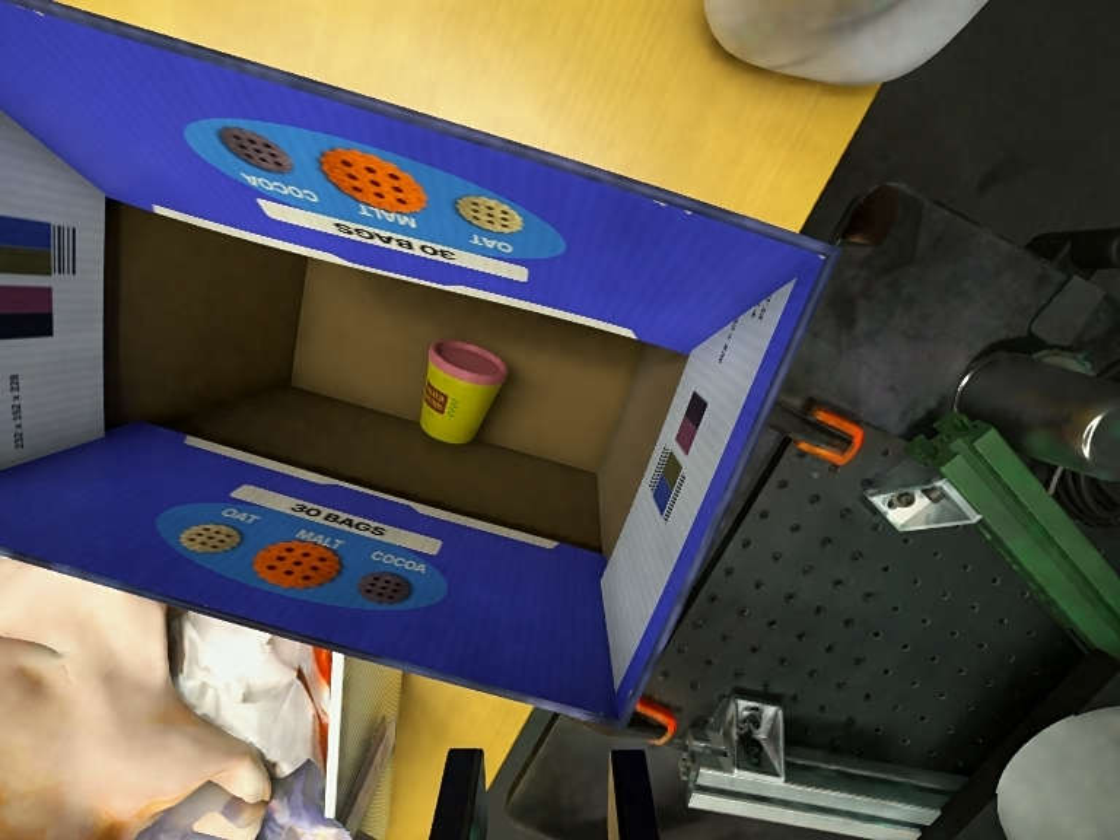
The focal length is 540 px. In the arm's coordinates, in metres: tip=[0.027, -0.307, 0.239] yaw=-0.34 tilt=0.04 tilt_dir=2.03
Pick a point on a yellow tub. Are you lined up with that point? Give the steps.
Yellow tub: at (445, 401)
Where the gripper would land: (568, 414)
Offset right in the image ≈ -0.076 m
Offset up in the image ≈ 0.021 m
Image right, in the arm's axes = (cos(yaw), sin(yaw)) = (cos(-0.34), sin(-0.34)) = (0.943, -0.333)
Image up, in the arm's axes = (-sin(yaw), cos(yaw)) = (0.333, 0.943)
Move = offset right × image right + offset up × image up = -0.076 × (0.943, -0.333) + 0.021 × (0.333, 0.943) = (-0.065, 0.045) m
Goal = tip + move = (0.027, -0.307) + (-0.065, 0.045) = (-0.038, -0.262) m
Length of the move = √((-0.065)² + 0.045²) = 0.079 m
Lined up (within 0.02 m)? 0.079 ≥ 0.02, so no
